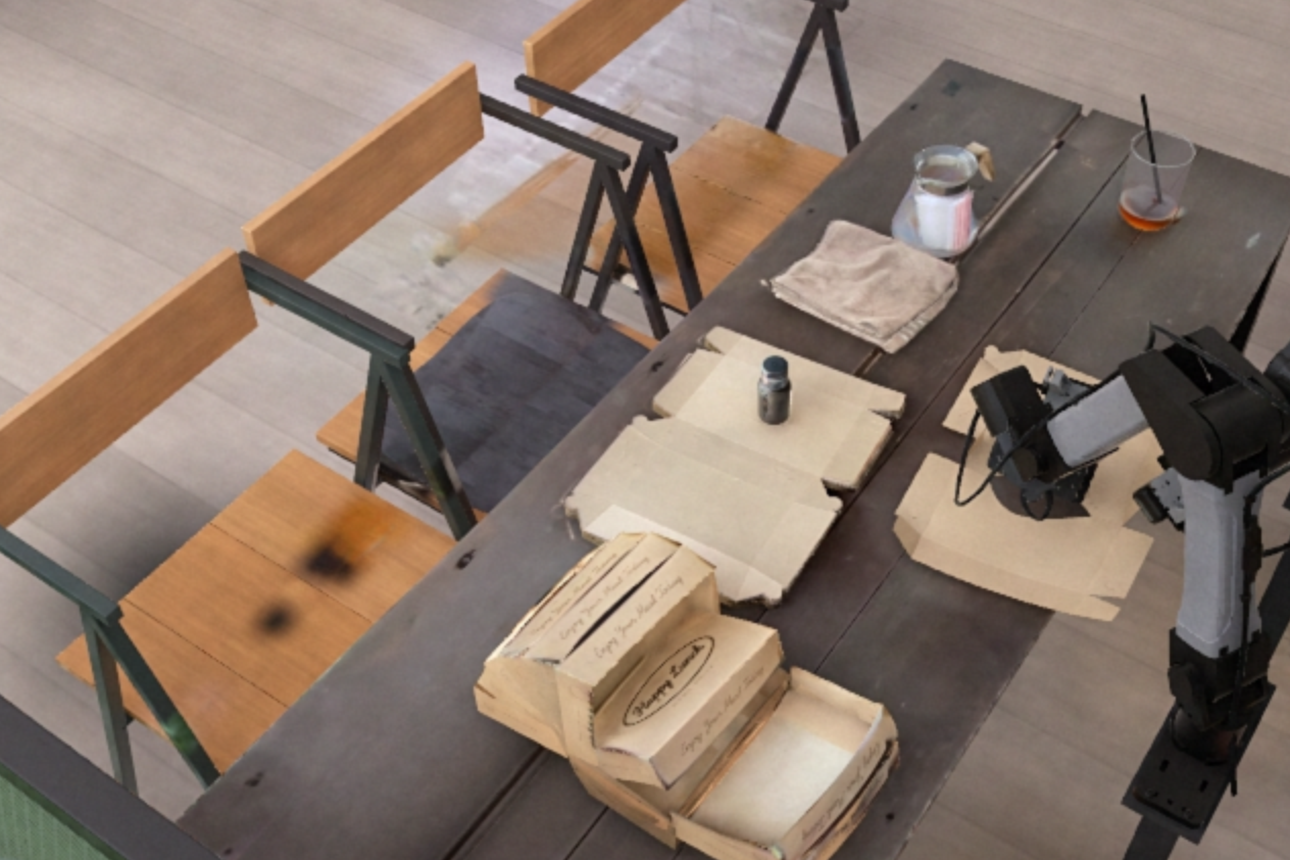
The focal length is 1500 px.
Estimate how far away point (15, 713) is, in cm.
115.0
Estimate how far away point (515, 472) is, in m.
2.140
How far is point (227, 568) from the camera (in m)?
2.016
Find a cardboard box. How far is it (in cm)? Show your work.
Pixel: (697, 732)
Opposite edges: (620, 787), (756, 623)
Span in the image = √((756 - 620)² + (787 - 623)²) = 213 px
Real span ≈ 21.0 cm
Depth = focal length · real span / span in the image = 1500 · 21.0 / 213 = 147.9 cm
